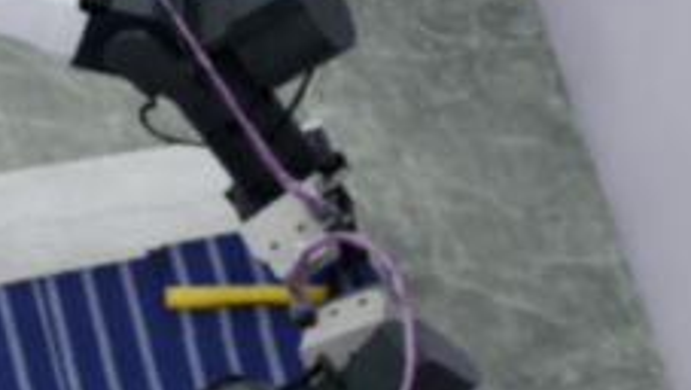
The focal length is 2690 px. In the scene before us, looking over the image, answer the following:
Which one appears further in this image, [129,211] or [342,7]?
[129,211]

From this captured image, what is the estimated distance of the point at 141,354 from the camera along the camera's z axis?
180.5 centimetres

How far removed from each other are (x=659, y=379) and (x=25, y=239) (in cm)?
46.1

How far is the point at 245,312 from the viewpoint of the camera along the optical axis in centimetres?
183.1

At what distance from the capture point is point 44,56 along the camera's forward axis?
2130 millimetres

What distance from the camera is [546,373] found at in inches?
76.09

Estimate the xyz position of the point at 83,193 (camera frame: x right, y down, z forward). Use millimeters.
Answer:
(-186, -1, 1905)

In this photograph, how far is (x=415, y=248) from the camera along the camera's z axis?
2.01 meters

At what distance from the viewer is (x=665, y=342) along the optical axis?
193.5 cm

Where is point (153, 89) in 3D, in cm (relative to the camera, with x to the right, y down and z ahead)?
(-12.1, -6.7, 170.2)

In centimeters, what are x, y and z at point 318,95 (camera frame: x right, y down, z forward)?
(-2.1, -7.7, 210.7)

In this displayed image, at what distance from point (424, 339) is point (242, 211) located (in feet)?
0.91

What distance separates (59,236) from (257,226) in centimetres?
23.1

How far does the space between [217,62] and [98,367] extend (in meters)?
0.23

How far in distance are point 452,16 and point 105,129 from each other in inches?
11.77

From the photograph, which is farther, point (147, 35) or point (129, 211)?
point (129, 211)

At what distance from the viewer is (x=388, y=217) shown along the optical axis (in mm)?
2026

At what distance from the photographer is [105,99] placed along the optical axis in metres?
2.10

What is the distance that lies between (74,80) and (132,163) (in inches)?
8.21

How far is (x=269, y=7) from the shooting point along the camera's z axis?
1.68m
